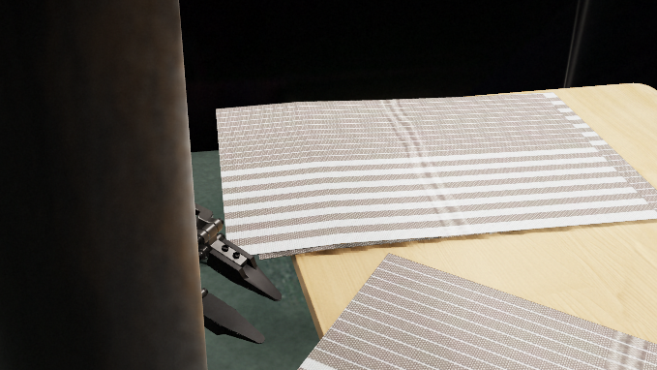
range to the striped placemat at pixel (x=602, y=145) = 0.9 m
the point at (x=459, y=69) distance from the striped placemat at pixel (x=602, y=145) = 1.3 m
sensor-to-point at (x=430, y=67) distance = 2.1 m
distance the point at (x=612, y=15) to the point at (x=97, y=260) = 2.1 m
